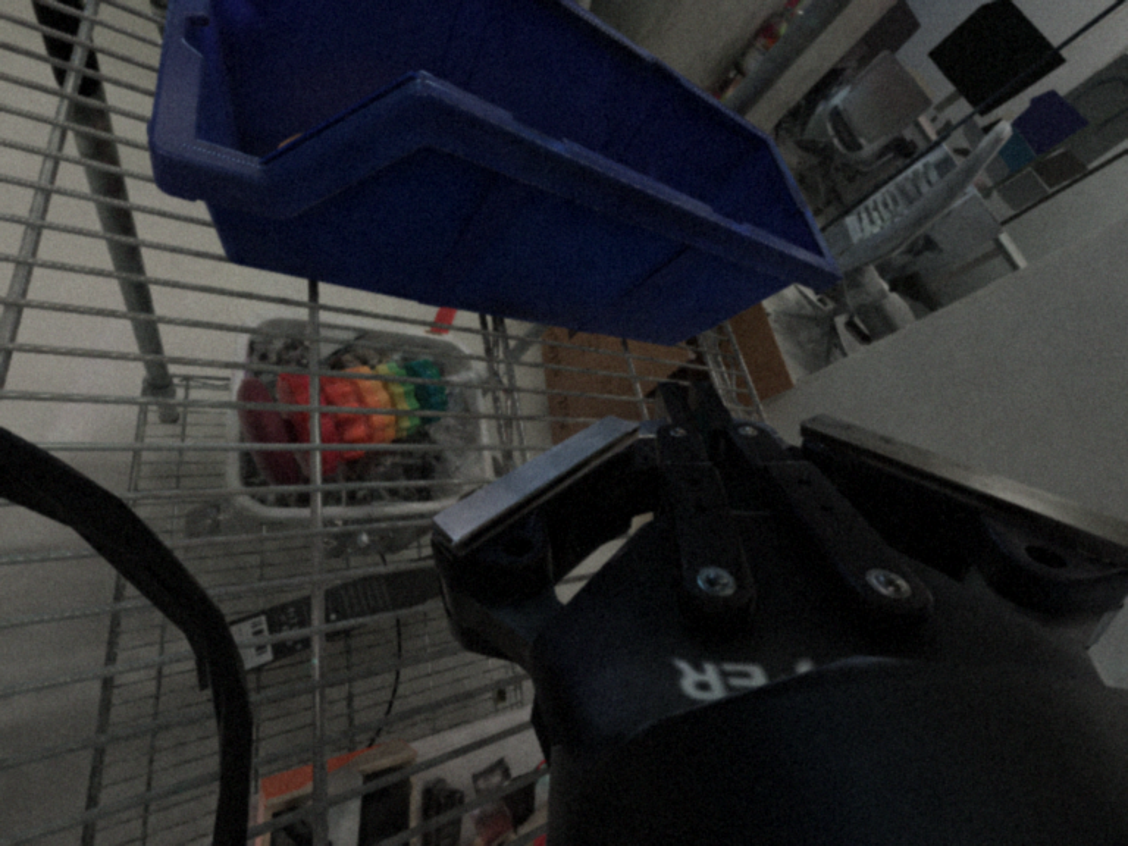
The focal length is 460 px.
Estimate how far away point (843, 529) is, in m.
0.08
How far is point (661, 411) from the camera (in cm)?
15.4
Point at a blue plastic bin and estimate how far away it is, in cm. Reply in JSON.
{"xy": [453, 199], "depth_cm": 20.1}
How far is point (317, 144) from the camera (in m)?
0.16
